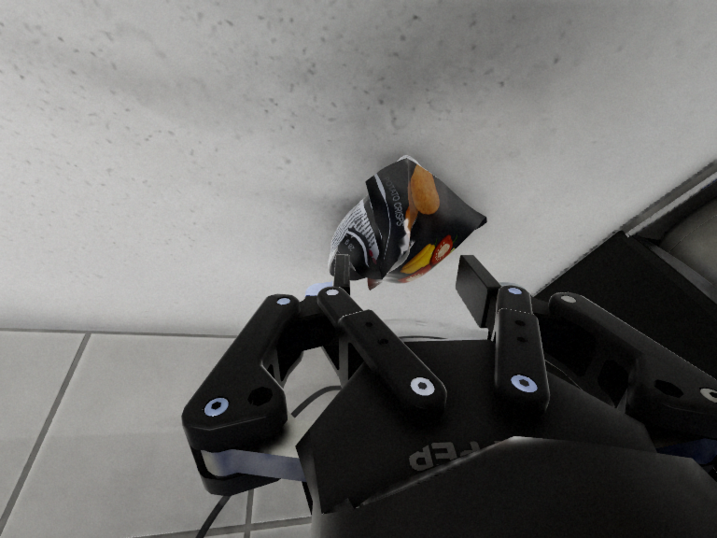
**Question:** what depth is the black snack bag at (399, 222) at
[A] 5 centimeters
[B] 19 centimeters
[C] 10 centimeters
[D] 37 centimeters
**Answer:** B

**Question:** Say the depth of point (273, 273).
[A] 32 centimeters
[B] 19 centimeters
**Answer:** A

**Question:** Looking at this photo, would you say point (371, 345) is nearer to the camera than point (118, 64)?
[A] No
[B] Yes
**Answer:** B

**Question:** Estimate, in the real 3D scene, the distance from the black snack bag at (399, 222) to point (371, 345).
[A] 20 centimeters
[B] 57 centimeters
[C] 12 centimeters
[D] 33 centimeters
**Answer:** C

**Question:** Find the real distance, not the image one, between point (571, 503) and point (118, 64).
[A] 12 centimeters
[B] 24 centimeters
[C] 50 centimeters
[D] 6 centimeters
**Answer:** B

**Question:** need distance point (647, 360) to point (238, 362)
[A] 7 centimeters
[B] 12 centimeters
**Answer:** B

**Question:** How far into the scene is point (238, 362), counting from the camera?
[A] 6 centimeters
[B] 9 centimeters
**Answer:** B

